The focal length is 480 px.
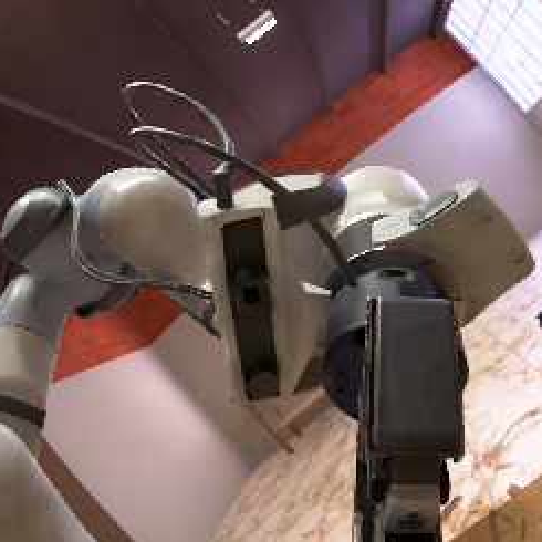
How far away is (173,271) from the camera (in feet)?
1.633

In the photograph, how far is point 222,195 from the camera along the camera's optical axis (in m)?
0.230

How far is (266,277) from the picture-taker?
25.0 cm

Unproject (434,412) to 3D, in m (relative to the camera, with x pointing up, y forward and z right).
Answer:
(-0.042, 0.133, 0.049)

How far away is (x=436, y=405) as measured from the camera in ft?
0.441

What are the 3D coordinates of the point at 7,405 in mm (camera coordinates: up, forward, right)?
(-148, 520, -334)

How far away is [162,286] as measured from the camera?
1.584ft

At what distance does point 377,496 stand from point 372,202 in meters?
0.220

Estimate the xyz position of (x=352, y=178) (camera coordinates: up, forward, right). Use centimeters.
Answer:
(7.5, 37.1, 6.3)

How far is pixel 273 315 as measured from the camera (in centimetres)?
26.5

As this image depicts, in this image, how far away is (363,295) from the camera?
9.08 inches

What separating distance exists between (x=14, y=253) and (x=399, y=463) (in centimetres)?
57.8

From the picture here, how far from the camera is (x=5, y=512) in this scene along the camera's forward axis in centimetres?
39.4

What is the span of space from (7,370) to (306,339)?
0.435m

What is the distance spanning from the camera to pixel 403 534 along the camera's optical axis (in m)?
0.130
